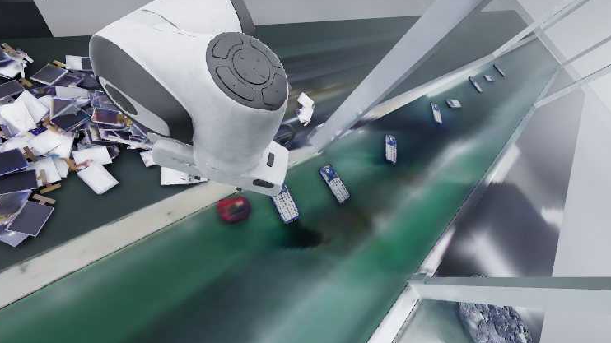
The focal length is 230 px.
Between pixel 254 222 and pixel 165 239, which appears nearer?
pixel 165 239

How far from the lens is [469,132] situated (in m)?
1.12

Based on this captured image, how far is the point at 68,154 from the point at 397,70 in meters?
0.58

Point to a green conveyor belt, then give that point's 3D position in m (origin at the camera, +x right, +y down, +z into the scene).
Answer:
[386, 228], at (0.232, 0.164, 0.661)

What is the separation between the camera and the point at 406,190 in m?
0.76

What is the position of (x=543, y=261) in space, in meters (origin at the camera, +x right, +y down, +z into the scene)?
(0.985, 0.372, 0.952)

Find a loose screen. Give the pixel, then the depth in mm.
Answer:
(16, 161), 359 mm

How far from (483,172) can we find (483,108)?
0.51m

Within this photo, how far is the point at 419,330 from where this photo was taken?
1.873ft

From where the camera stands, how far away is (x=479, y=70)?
5.012ft

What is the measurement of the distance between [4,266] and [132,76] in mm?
385

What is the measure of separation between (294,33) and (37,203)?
80.8 centimetres

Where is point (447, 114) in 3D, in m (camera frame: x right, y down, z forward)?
(0.669, -0.268, 1.091)

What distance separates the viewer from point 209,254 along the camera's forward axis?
44.3cm

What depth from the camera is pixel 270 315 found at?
447 millimetres

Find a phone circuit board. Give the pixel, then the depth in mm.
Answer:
(279,201), 539 mm

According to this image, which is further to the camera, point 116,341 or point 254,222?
point 254,222

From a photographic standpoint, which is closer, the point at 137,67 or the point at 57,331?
the point at 137,67

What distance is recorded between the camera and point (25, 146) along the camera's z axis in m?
0.37

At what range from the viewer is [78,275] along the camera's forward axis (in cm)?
35.5
